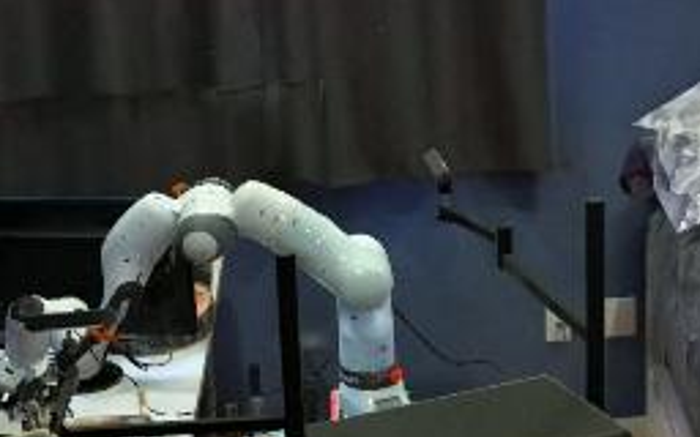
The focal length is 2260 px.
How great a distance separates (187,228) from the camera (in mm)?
4411

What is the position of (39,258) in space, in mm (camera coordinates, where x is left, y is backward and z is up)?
(696, -5101, -89)

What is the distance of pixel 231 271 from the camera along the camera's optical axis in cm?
621.6

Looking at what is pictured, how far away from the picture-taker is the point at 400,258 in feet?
20.536

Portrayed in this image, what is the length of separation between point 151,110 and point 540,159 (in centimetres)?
105.6

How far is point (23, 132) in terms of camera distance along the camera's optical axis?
235.10 inches

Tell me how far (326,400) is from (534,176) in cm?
86.1

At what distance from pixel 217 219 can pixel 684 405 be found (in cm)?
170.5

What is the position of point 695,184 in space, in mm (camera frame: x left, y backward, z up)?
(-904, -5901, 90)

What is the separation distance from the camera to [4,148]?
5.968 metres

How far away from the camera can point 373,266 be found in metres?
4.432

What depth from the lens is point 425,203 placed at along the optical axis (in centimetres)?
621.9

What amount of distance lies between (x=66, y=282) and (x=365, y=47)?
126.9 cm

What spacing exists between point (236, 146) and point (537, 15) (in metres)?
0.870

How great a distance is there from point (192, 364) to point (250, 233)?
0.871 metres

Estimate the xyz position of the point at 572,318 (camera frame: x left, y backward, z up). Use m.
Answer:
(-0.434, -4.397, -0.194)

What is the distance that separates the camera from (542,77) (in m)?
6.067

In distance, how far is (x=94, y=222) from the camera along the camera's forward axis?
5.071m
